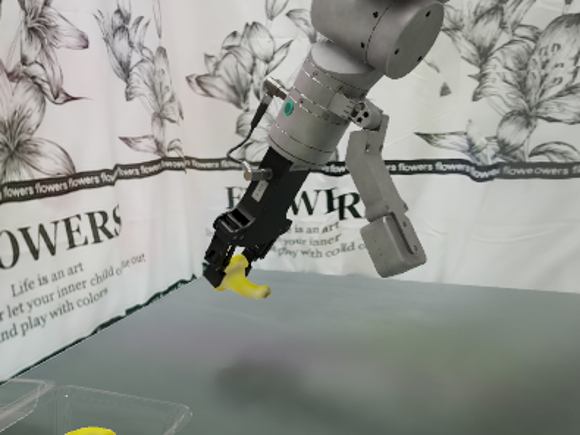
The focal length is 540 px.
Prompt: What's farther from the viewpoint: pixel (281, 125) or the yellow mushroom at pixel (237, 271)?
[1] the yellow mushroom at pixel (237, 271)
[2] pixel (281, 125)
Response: 1

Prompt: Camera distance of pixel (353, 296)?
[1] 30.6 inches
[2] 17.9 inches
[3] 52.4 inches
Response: 1

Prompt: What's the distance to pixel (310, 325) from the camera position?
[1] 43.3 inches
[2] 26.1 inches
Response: 2

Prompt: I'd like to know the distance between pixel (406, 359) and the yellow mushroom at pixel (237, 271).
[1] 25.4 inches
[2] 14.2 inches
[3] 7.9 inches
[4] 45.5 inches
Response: 3

